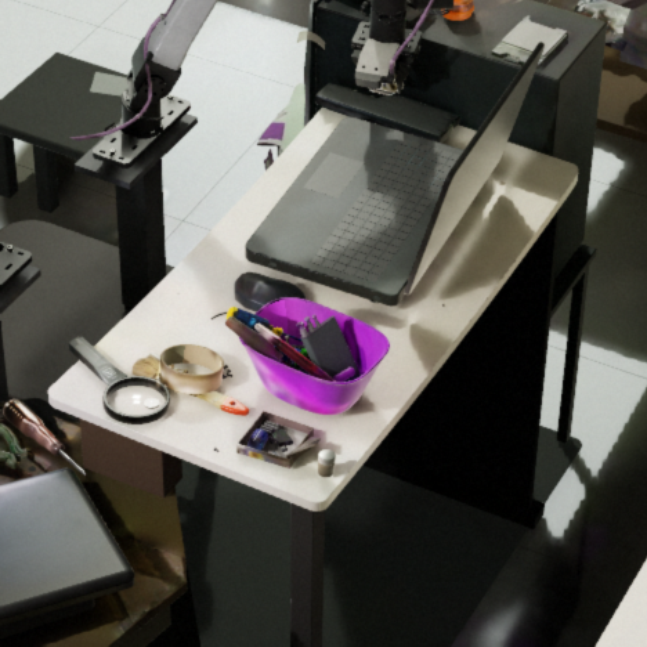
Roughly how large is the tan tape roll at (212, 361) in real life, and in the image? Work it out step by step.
Actual size ≈ 9.0 cm
Edges: (159, 369), (223, 369)
Size in the image = 223 - 159 = 64 px
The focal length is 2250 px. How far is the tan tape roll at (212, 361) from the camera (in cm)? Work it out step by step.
Depth = focal length × actual size / size in the image = 2250 × 9.0 / 64 = 316.4 cm
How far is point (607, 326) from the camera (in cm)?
456.7
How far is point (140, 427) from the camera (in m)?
3.113
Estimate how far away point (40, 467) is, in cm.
321.9
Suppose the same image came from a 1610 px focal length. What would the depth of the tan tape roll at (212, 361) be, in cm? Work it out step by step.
Depth = focal length × actual size / size in the image = 1610 × 9.0 / 64 = 226.4 cm
